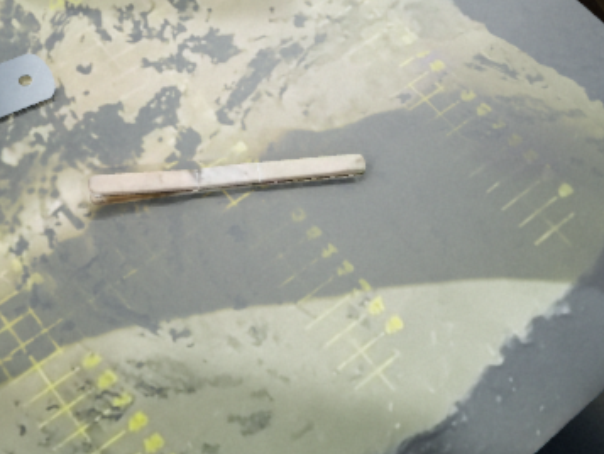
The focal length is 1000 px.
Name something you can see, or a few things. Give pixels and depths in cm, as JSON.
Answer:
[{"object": "wooden stick", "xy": [139, 190], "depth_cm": 40.4}]

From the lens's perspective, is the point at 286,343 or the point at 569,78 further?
the point at 569,78

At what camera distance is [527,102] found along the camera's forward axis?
0.45 meters

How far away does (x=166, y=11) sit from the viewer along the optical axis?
1.492 ft

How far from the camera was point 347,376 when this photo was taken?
384 millimetres

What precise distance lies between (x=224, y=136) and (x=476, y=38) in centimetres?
13.0

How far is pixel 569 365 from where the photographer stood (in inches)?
15.49

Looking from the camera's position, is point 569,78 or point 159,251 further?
point 569,78

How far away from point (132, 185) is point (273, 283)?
0.07 metres

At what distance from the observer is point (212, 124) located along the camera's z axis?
16.91 inches

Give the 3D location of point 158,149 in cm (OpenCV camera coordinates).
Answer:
(-6.1, -3.3, 42.2)

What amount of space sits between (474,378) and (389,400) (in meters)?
0.04

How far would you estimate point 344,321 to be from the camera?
15.52 inches

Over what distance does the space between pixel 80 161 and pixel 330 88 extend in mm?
114

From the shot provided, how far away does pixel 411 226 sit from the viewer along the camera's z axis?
1.362ft

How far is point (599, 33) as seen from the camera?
0.47 meters

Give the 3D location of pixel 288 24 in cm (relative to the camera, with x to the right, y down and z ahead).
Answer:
(-0.6, -9.4, 45.7)
